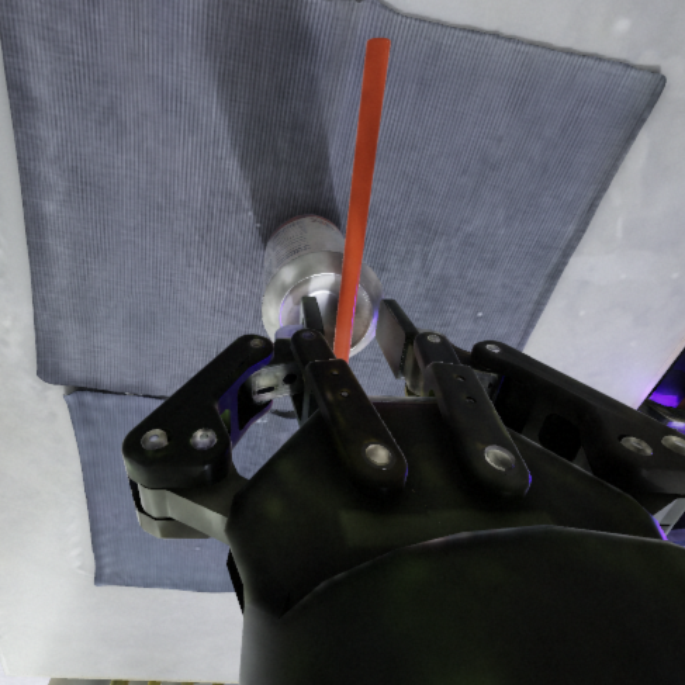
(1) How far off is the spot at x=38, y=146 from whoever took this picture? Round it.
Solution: 19 cm
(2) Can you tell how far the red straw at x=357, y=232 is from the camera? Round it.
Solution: 15 cm
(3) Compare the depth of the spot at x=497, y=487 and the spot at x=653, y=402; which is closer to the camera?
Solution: the spot at x=497, y=487
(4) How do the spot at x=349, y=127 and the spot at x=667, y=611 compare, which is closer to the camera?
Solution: the spot at x=667, y=611
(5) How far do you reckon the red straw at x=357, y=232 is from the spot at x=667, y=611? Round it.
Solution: 13 cm
